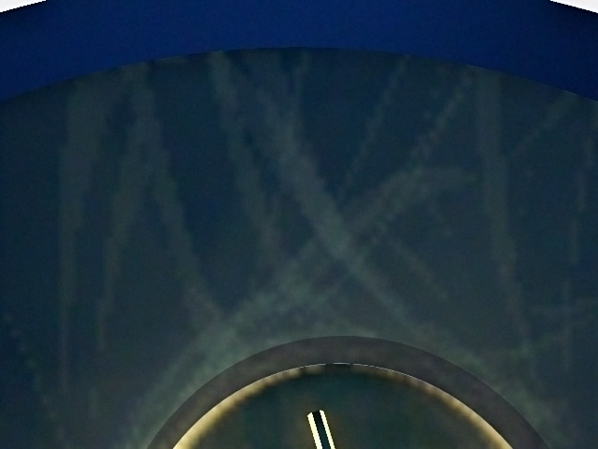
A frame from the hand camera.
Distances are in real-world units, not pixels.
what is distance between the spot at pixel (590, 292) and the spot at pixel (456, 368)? 5.0 cm
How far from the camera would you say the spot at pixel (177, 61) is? 5.4 cm
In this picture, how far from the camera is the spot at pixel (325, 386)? 13.7 cm
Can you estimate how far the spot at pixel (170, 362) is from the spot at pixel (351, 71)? 5.6 cm
